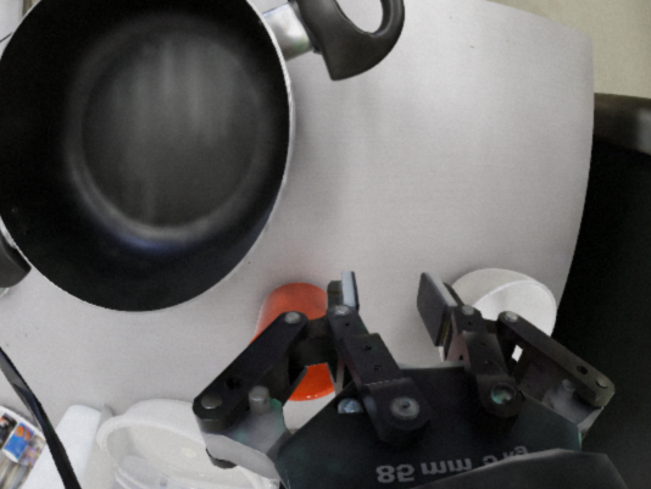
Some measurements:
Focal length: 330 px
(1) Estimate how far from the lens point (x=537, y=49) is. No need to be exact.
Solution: 24 cm
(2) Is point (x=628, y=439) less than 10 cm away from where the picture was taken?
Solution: no
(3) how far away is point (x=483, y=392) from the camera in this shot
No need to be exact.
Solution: 7 cm
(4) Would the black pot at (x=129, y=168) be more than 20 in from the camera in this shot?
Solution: no
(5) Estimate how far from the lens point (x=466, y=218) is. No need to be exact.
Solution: 31 cm
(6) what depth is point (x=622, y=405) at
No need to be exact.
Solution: 27 cm
